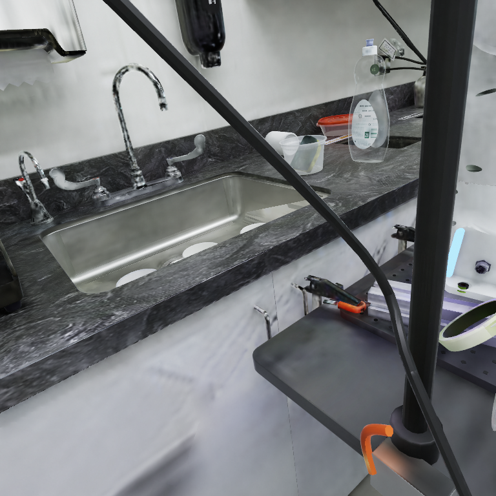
Checking: how far is the pale grey sheet at pixel x=24, y=64 from my camera right now? (in cm) 71.2 cm
Set the gripper width for the clear plastic bottle at pixel x=363, y=119: how wide is it? (in cm) 8.8 cm
How far is the small faucet at pixel x=36, y=206 from the ring at pixel x=485, y=310? (in cm) 86.6 cm
